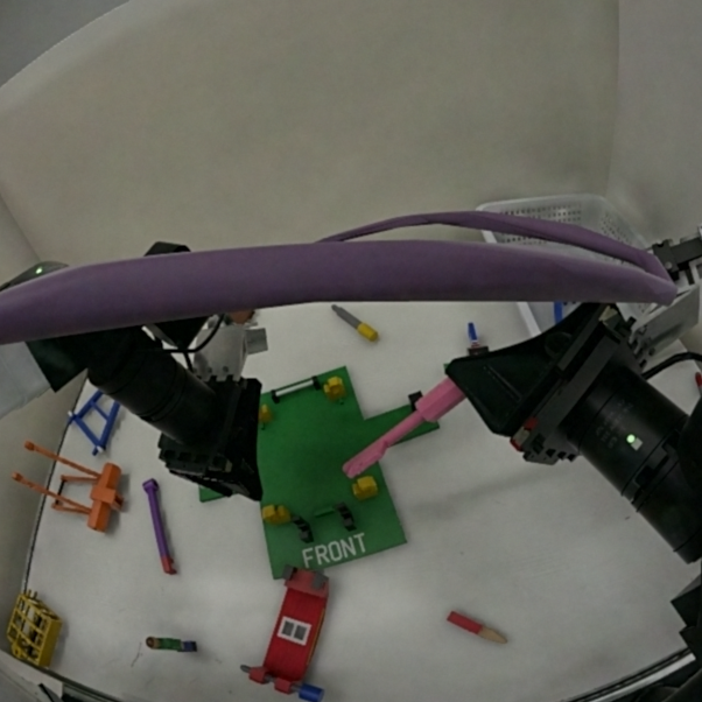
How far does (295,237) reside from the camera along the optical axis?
26.98 inches

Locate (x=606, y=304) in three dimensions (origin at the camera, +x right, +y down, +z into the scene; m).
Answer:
(0.135, -0.022, 0.176)

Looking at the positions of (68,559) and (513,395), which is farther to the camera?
(68,559)

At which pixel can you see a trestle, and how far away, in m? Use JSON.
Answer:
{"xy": [92, 400], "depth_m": 0.640}

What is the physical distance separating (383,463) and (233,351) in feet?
0.785

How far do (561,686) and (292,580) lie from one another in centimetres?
30.7

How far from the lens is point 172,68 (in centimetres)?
43.6

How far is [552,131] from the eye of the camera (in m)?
0.541

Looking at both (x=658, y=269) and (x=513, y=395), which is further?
(x=513, y=395)

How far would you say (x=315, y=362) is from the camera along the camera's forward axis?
613 millimetres

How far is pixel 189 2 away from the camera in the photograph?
1.196 ft

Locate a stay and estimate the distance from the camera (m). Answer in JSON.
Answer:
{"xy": [147, 485], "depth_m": 0.498}

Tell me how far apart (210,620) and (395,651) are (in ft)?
0.718

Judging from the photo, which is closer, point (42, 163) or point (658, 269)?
point (658, 269)

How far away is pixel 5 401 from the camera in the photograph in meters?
0.161

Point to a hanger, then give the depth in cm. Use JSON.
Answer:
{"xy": [98, 521], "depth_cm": 45.3}

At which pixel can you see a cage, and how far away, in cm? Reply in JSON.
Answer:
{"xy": [53, 623], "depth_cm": 35.1}

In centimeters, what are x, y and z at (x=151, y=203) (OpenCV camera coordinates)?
(-36.0, -25.4, 60.2)

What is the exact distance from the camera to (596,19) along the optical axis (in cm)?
37.8

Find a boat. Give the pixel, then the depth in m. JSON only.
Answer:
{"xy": [295, 629], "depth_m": 0.343}

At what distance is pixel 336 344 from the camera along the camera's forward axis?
628 mm

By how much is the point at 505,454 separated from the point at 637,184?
52.9 cm
